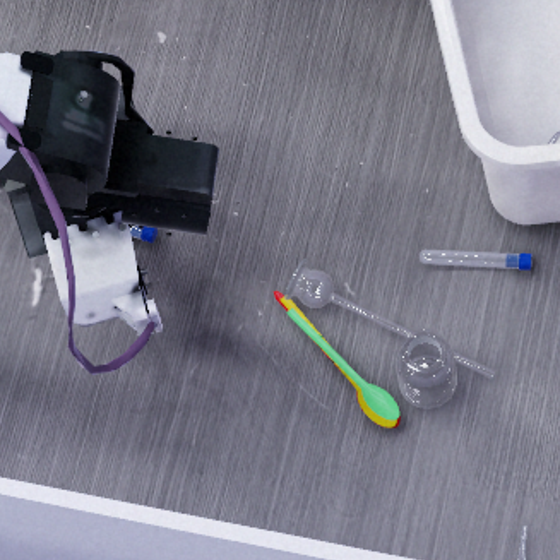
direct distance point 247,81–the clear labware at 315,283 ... 20 cm
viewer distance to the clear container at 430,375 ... 154 cm
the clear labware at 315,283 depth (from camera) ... 161 cm
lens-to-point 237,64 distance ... 172 cm
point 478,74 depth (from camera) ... 169 cm
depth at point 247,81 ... 171 cm
